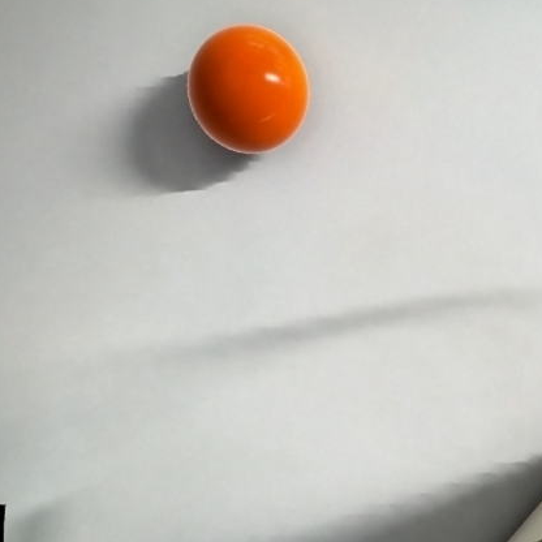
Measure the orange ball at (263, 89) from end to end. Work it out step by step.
Physical size: about 5.1 cm
Edges: (187, 89), (308, 89)
Apparent size = 308 - 187 = 121 px
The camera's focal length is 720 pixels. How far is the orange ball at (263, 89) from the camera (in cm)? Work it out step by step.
Distance from the camera = focal length * physical size / apparent size = 720 * 5.1 / 121 = 30.3 cm
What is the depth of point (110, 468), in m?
0.359
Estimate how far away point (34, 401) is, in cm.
35.8
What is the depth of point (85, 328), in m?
0.354
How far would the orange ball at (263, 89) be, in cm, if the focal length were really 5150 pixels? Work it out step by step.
Distance from the camera = focal length * physical size / apparent size = 5150 * 5.1 / 121 = 217.1 cm
